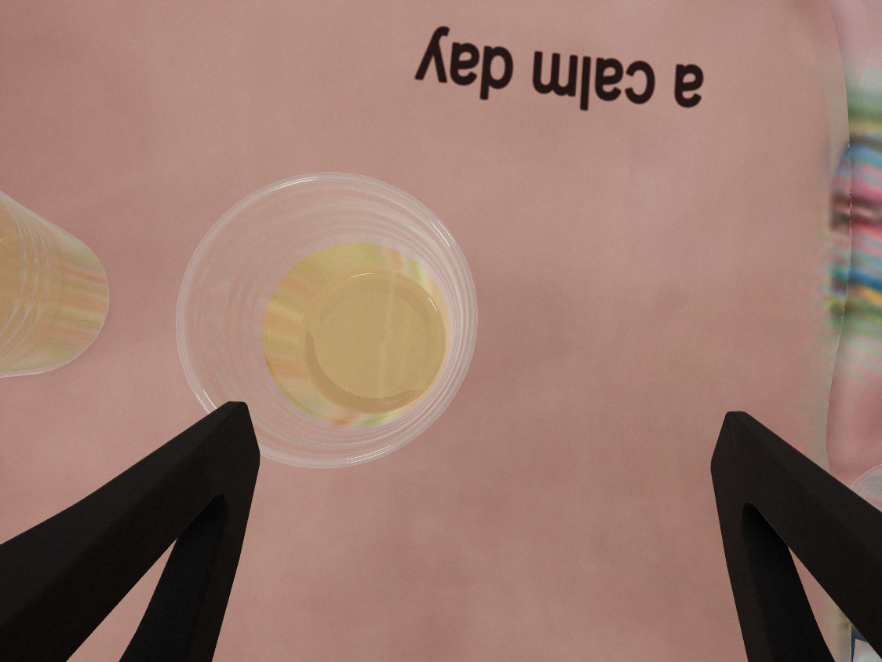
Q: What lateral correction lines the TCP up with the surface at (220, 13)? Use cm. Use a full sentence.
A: The sideways correction needed to align the end effector with the surface at (220, 13) is 9.6 cm to the left.
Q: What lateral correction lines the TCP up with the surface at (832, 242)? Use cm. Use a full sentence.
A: The sideways correction needed to align the end effector with the surface at (832, 242) is 12.2 cm to the right.
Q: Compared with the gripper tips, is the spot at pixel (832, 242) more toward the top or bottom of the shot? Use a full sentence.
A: The spot at pixel (832, 242) is nearer the top of the shot than the gripper tips.
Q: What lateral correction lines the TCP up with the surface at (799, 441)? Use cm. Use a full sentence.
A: The sideways correction needed to align the end effector with the surface at (799, 441) is 10.6 cm to the right.
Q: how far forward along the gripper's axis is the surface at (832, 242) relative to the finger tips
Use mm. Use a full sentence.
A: Moving straight along its axis, the tool tip reaches the level of the surface at (832, 242) after 126 mm.
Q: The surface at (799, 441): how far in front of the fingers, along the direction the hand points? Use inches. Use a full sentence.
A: Depth-wise, along the approach, the surface at (799, 441) lies in front of the fingers by 3.1 in.
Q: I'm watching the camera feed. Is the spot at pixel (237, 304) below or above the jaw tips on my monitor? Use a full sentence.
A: In the image, the spot at pixel (237, 304) is above the jaw tips.
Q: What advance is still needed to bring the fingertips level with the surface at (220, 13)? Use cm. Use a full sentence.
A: Projected onto the approach axis, the distance from the fingertips to the surface at (220, 13) comes to 17.0 cm.
